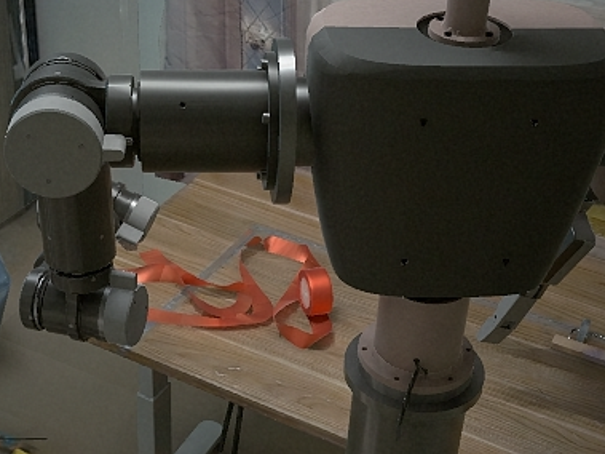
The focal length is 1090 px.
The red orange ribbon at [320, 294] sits 76.7in from the camera.
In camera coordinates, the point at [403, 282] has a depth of 43.7in.
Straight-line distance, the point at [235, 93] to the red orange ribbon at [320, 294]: 36.8in.
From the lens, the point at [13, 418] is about 116.7in away.
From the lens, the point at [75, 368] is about 124.3in away.
